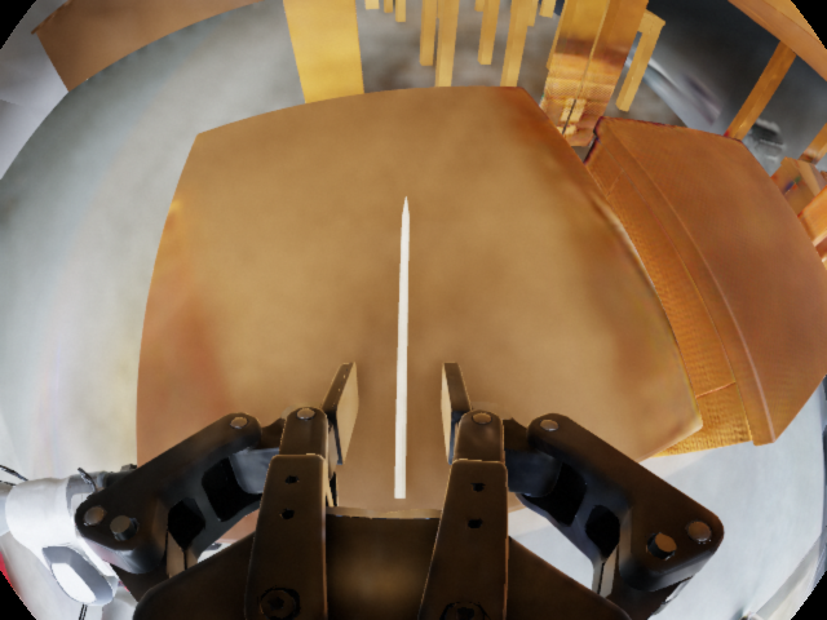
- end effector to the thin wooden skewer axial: 1.6cm
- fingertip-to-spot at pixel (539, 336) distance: 6.8cm
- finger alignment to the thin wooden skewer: 0.2cm to the right, 1.6cm up
